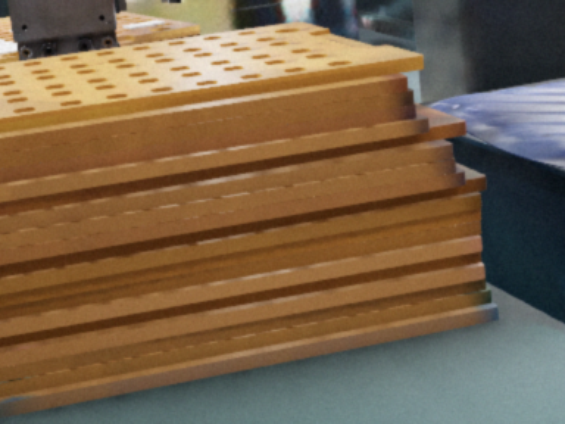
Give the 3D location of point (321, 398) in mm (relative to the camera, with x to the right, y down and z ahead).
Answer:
(20, 97, 902)

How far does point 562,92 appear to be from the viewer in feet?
4.658

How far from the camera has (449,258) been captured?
992 millimetres

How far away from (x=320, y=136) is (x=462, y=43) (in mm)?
748

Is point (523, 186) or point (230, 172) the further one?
point (523, 186)

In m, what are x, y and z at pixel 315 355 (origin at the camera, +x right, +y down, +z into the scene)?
(0.018, 0.080, 0.967)

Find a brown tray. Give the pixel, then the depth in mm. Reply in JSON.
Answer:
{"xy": [396, 243], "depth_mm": 982}

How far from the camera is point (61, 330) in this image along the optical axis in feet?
3.094

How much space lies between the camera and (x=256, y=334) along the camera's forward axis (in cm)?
96.4

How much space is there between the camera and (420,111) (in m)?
1.035

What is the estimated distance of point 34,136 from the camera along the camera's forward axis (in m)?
0.920

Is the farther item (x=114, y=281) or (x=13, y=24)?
(x=13, y=24)

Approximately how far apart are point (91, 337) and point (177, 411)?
69mm

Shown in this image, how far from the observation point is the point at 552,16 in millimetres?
1687

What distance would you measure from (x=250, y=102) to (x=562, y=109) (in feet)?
1.517

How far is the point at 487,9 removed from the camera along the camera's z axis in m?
1.663

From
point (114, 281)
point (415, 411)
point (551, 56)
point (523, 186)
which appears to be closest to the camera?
point (415, 411)

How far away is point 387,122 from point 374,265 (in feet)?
0.264
